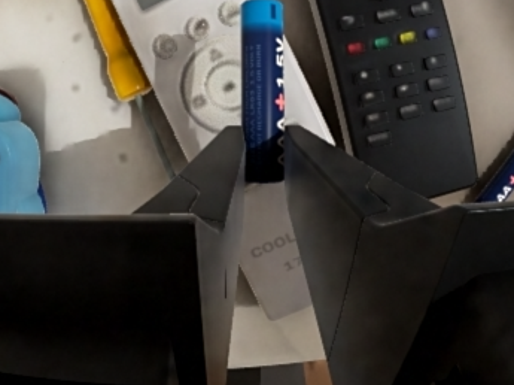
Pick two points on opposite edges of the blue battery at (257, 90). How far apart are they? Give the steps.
Actual span: about 1.1 cm
Edges: (241, 90), (284, 90)
Span in pixels = 284 - 241 = 43 px
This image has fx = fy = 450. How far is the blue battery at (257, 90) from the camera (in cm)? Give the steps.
Distance from the camera = focal length * actual span / span in pixels = 450 * 1.1 / 43 = 11.5 cm
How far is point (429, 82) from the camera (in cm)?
14.8
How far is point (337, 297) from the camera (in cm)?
7.4
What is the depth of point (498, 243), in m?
0.040
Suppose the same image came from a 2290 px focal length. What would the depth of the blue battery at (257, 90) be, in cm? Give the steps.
Distance from the camera = focal length * actual span / span in pixels = 2290 * 1.1 / 43 = 58.6 cm
